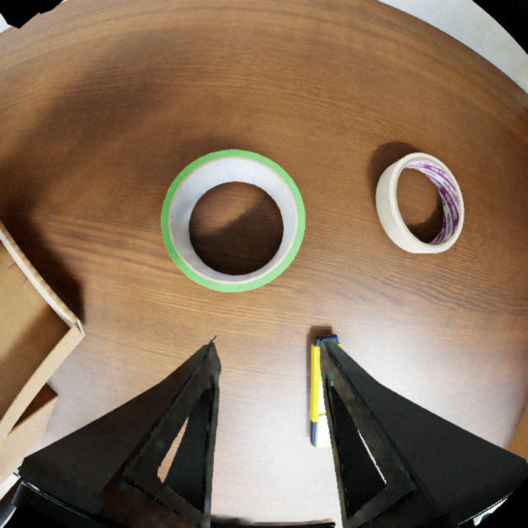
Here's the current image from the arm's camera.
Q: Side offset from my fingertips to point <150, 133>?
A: left: 0.105 m
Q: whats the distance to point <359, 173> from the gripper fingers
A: 0.181 m
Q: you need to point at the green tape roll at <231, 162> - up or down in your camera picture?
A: up
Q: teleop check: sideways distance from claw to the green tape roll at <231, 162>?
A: left: 0.024 m
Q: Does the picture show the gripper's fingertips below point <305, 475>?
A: no
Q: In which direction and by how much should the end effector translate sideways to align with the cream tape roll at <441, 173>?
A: right: 0.164 m
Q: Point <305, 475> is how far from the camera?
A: 0.213 m
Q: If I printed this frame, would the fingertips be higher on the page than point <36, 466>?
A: yes
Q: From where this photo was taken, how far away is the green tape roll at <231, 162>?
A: 0.159 m
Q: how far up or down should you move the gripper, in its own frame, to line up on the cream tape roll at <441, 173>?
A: up: 0.070 m
